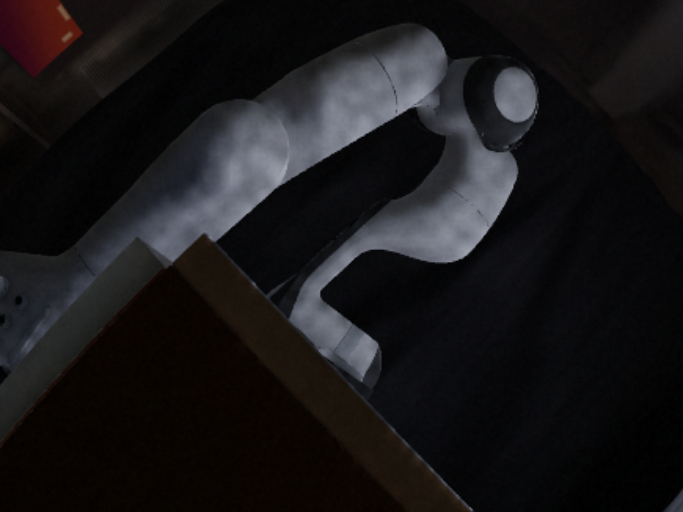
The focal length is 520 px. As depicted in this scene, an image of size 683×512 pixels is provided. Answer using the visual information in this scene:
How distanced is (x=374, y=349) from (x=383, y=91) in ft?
1.042

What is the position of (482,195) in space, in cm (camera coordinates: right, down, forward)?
(18.0, -8.0, 64.7)

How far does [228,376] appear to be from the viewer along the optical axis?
116mm

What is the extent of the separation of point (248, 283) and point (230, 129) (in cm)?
36.5

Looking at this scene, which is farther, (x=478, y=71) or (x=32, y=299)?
(x=478, y=71)

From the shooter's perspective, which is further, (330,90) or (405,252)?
(405,252)

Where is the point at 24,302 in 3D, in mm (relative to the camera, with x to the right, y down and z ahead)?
(-328, 39, 467)

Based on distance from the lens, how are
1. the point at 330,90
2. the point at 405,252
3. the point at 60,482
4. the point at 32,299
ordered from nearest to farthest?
the point at 60,482
the point at 32,299
the point at 330,90
the point at 405,252

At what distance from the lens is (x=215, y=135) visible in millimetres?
455

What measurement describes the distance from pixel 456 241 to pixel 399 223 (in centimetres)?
7.5

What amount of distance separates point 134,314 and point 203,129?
0.374 m

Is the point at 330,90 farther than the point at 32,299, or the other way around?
the point at 330,90

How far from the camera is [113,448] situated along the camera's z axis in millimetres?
111

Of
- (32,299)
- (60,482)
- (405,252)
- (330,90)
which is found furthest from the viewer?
(405,252)

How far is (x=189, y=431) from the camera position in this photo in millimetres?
113

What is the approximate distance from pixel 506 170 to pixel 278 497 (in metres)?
0.619

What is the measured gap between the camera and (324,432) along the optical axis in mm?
115

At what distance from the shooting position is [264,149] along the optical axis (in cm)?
46.7

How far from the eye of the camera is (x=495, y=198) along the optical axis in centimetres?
65.6

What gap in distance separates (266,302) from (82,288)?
448 millimetres

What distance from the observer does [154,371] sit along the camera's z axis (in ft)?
0.378

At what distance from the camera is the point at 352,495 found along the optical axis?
4.42 inches

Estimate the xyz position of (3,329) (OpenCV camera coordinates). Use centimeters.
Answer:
(-35.8, 6.7, 46.7)
